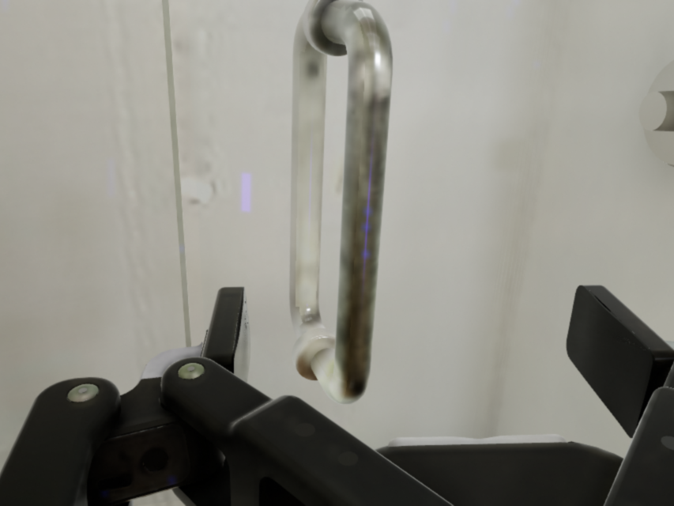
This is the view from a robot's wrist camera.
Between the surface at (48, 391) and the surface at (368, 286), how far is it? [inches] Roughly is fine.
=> 9 in.
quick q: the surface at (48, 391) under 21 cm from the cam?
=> Yes.
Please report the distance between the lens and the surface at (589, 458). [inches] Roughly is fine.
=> 4 in.
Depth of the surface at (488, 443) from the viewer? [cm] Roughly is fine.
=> 10 cm.
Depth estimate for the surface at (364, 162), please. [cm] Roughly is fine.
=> 28 cm.
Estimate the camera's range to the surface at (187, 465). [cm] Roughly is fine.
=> 11 cm.
